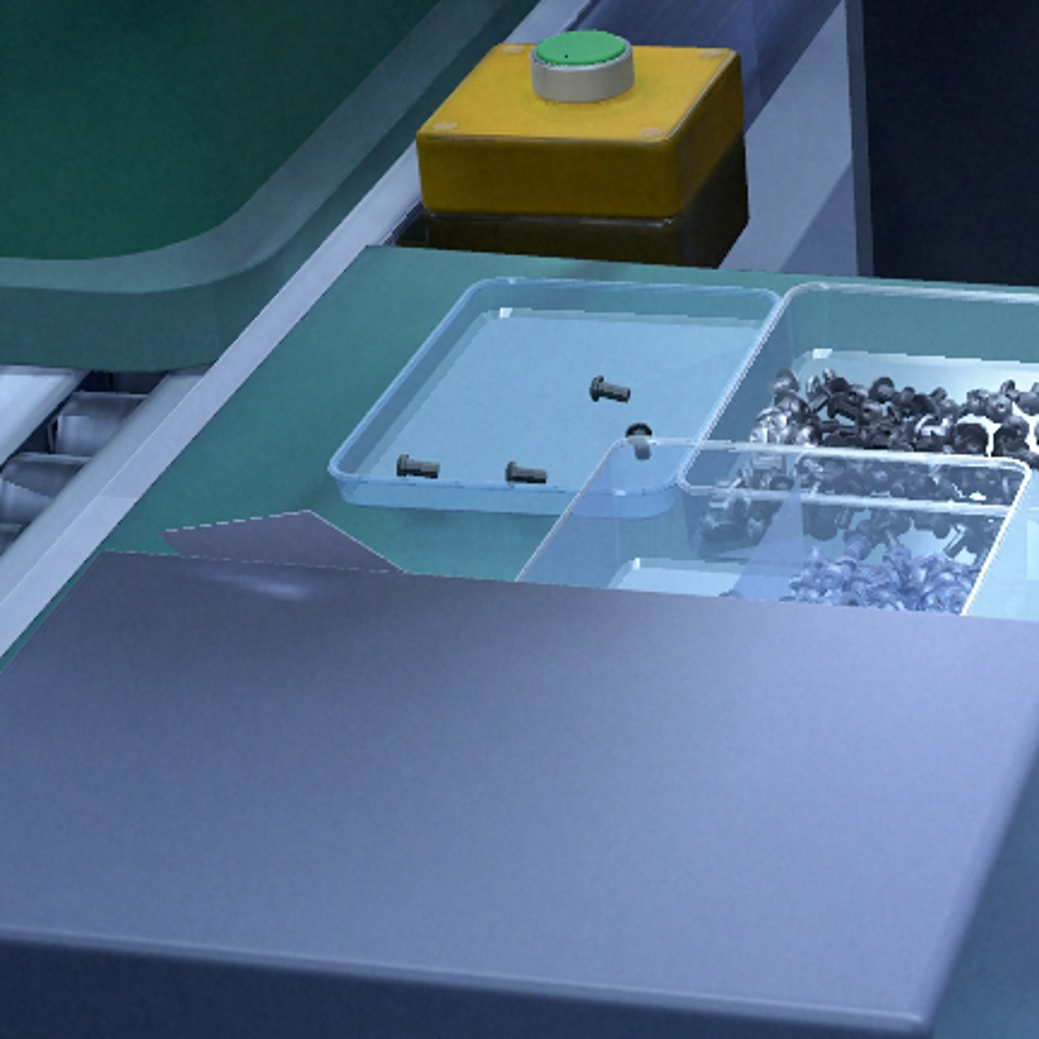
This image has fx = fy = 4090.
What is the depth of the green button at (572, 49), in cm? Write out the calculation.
Real size ≈ 2.5 cm
Edges: (536, 49), (625, 49)
Apparent size = 625 − 536 = 89 px
Distance from the camera = focal length × real size ÷ apparent size = 4090 × 2.5 ÷ 89 = 114.9 cm
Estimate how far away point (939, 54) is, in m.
1.242
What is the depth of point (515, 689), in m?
0.725
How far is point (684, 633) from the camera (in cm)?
74.1
